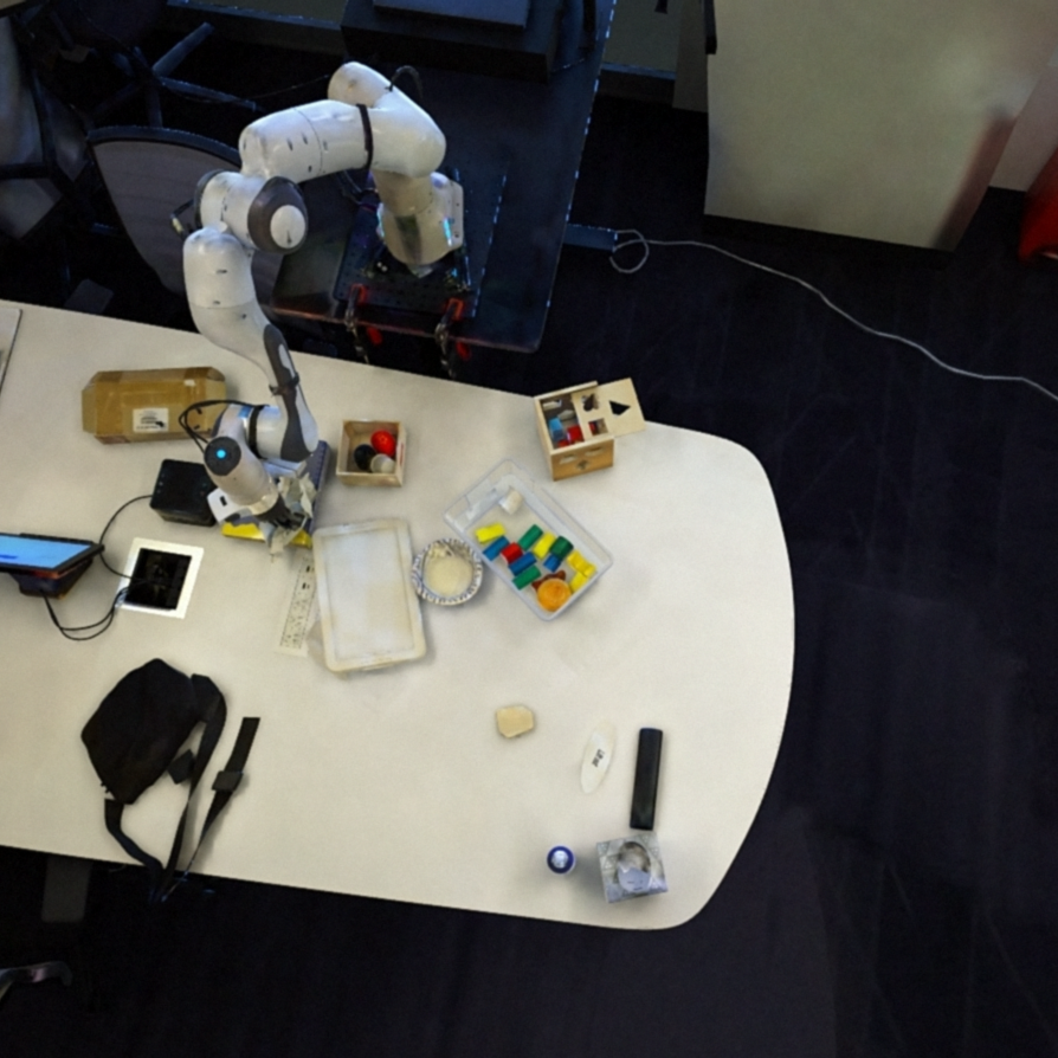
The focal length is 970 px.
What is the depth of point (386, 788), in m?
1.968
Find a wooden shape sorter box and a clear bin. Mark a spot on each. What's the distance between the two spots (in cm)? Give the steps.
Wooden shape sorter box: pixel (608, 428), depth: about 204.6 cm
Clear bin: pixel (472, 505), depth: about 207.4 cm
Gap in the image plane: about 33.3 cm
Depth gap = 207.4 - 204.6 = 2.8 cm
Straight-line distance = sqrt(gap in the image plane^2 + depth gap^2) = sqrt(33.3^2 + 2.8^2) = 33.4 cm
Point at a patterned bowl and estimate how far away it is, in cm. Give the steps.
Position in the image: (460, 569)
Opposite edges: (423, 550), (470, 597)
Apparent span = sqrt((470 - 423)^2 + (597 - 550)^2) = 66 px
True span: about 14.8 cm
Depth = focal length * true span / apparent span = 970 * 14.8 / 66 = 217.5 cm
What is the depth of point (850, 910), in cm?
262.4
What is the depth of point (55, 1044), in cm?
252.1
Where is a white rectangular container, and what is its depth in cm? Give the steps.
Position in the image: (371, 562)
Opposite edges: (318, 602), (415, 588)
Apparent span = sqrt((415 - 318)^2 + (602 - 588)^2) = 98 px
True span: about 20.1 cm
Depth = focal length * true span / apparent span = 970 * 20.1 / 98 = 198.9 cm
